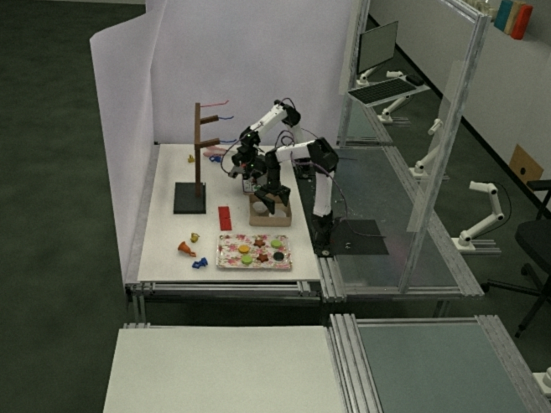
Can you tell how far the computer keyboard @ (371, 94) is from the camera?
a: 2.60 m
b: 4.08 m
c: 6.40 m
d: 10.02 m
a
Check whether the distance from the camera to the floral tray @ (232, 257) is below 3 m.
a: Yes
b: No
a
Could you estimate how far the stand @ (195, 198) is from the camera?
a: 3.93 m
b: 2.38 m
b
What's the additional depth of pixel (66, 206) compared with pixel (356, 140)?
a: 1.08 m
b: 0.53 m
b
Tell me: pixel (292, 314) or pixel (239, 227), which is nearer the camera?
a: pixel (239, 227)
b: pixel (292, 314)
a
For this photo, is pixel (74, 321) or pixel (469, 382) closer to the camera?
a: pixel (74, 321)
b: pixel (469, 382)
b
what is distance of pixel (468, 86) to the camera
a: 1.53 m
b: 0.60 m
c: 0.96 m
a
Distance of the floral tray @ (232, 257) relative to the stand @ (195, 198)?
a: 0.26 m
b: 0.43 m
b
